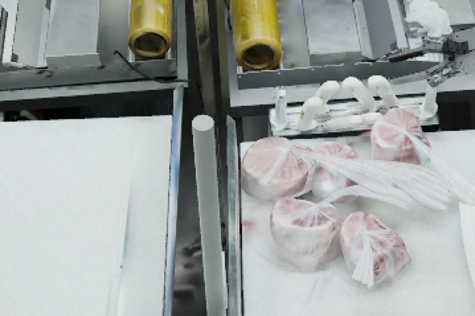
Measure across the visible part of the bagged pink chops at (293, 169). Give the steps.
True size: about 29.2 cm
Edges: (240, 169), (382, 169)
Size in the image = 382 - 240 = 142 px
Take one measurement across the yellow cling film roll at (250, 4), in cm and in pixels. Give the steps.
True size: about 10.2 cm
Edges: (231, 6), (276, 3)
Size in the image = sqrt((276 - 231)^2 + (6 - 3)^2) = 45 px
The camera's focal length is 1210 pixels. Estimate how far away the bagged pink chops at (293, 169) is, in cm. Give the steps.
Distance = focal length * true size / size in the image = 1210 * 29.2 / 142 = 248.8 cm
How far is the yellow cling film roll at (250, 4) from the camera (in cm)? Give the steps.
Distance = focal length * true size / size in the image = 1210 * 10.2 / 45 = 274.3 cm
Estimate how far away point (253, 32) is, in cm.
266.1
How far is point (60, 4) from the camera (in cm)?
281.8
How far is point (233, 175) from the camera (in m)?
2.455
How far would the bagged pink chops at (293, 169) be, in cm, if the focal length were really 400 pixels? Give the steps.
Distance = focal length * true size / size in the image = 400 * 29.2 / 142 = 82.3 cm
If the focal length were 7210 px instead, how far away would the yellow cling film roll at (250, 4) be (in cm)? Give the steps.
Distance = focal length * true size / size in the image = 7210 * 10.2 / 45 = 1634.3 cm
